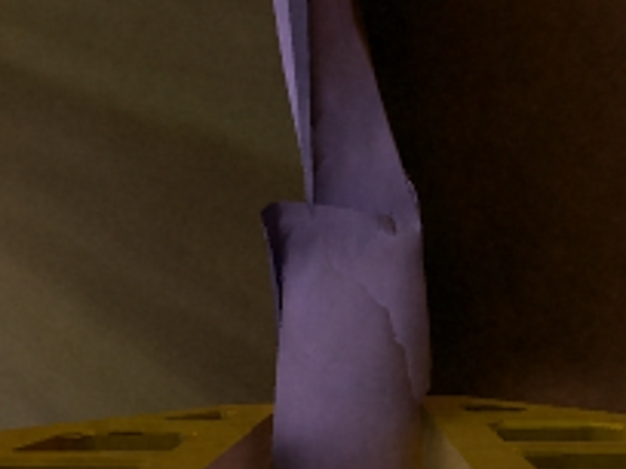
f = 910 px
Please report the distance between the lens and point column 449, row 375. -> Approximately 14.7 centimeters.
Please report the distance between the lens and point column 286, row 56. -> Approximately 7.3 centimeters.
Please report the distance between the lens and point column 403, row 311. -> Approximately 7.5 centimeters.
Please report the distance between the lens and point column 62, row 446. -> Approximately 7.3 centimeters.
